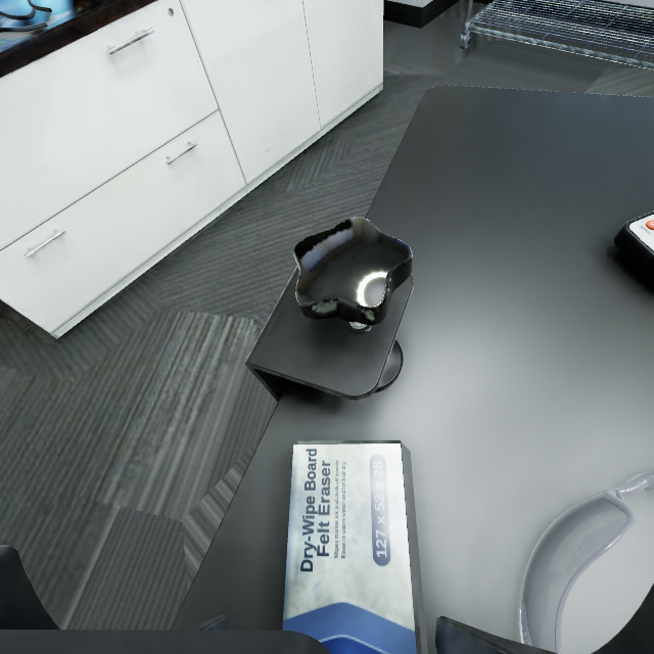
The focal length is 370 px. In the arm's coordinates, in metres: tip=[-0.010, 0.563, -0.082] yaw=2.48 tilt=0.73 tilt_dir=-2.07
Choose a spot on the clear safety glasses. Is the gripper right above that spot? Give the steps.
Clear safety glasses: at (570, 558)
Spot straight below the gripper: (335, 623)
Gap right in the image ≈ 0.087 m
Gap up in the image ≈ 0.022 m
Image right, in the arm's axes = (cos(yaw), sin(yaw)) = (cos(2.48), sin(2.48)) = (-0.789, 0.614)
Image up, in the arm's axes = (-sin(yaw), cos(yaw)) = (-0.614, -0.789)
Move = gap right · image right + gap up · image up = 0.087 · (-0.789, 0.614) + 0.022 · (-0.614, -0.789) = (-0.082, 0.036) m
Target = tip + move = (-0.010, 0.563) + (-0.082, 0.036) = (-0.092, 0.599) m
Length of the move = √((-0.082)² + 0.036²) = 0.090 m
Lined up (within 0.02 m)? 0.090 ≥ 0.02, so no
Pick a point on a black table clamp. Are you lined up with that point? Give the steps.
Black table clamp: at (359, 318)
Spot straight below the gripper: (335, 623)
Gap right in the image ≈ 0.017 m
Gap up in the image ≈ 0.099 m
Image right, in the arm's axes = (cos(yaw), sin(yaw)) = (cos(2.48), sin(2.48)) = (-0.789, 0.614)
Image up, in the arm's axes = (-sin(yaw), cos(yaw)) = (-0.614, -0.789)
Move = gap right · image right + gap up · image up = 0.017 · (-0.789, 0.614) + 0.099 · (-0.614, -0.789) = (-0.074, -0.068) m
Target = tip + move = (-0.010, 0.563) + (-0.074, -0.068) = (-0.084, 0.495) m
Length of the move = √((-0.074)² + (-0.068)²) = 0.100 m
Lined up (within 0.02 m)? 0.100 ≥ 0.02, so no
